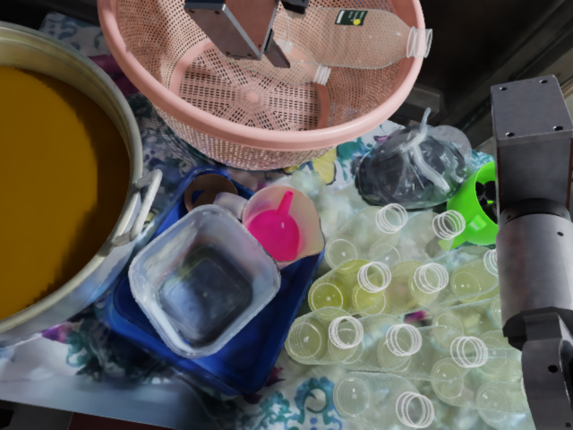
Measured in 3D, the distance from pixel 472,26 to the clear bottle at 353,46 is 504mm.
Comparing pixel 555,73 with the clear square container at 168,283, the nearer to the camera is the clear square container at 168,283.
The depth of the pink colander at 142,80 is 405mm.
Seen from the camera, pixel 534,205 lies at a depth of 288mm.
Measured from the camera, pixel 118,243 is 360mm away.
Along the optical axis, pixel 455,86 lies beyond pixel 516,59 by 181mm.
